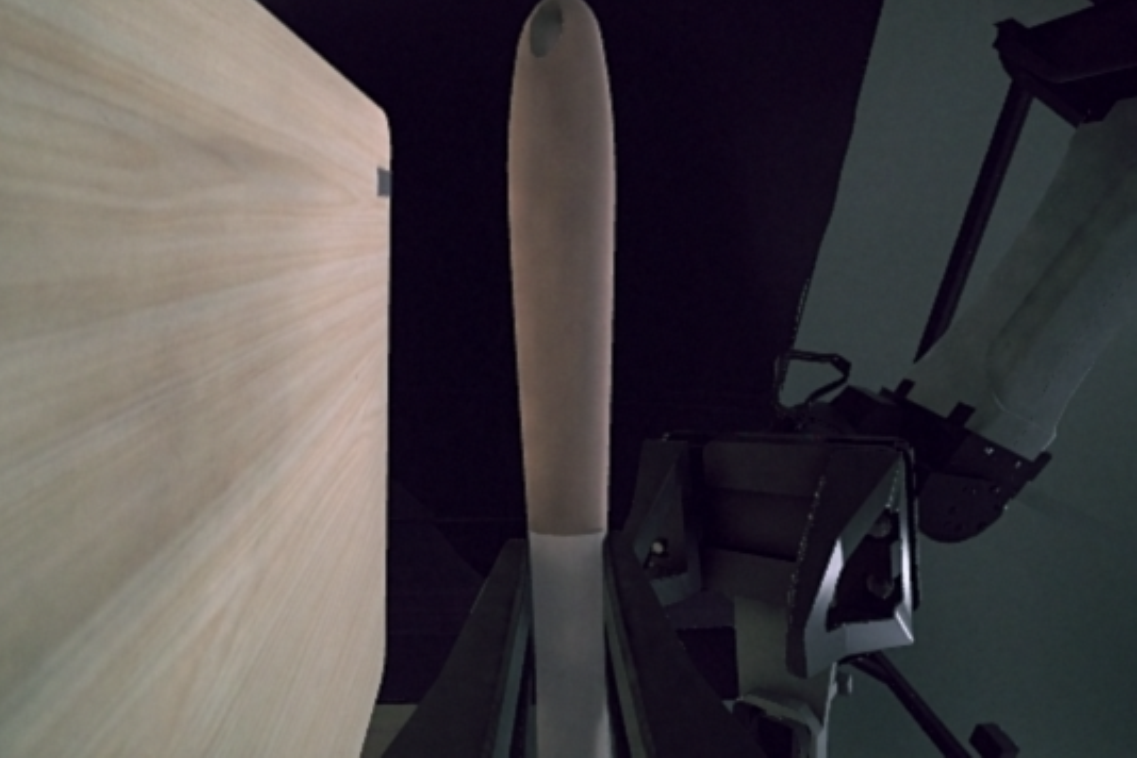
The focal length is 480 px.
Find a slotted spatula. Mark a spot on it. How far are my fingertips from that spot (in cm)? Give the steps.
Where the fingertips would meet: pixel (566, 554), depth ≈ 9.7 cm
Slotted spatula: pixel (554, 67), depth ≈ 9.9 cm
Forward = object depth − fingertip depth = 9.9 − 9.7 = 0.2 cm
Right of the fingertips ≈ -0.2 cm
Down from the fingertips ≈ -10.0 cm
Straight-line distance = √(forward² + right² + down²) = √(0.2² + (-0.2)² + (-10.0)²) = 10.0 cm
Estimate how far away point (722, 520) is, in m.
0.211
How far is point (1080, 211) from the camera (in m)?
0.240
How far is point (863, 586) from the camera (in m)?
0.167
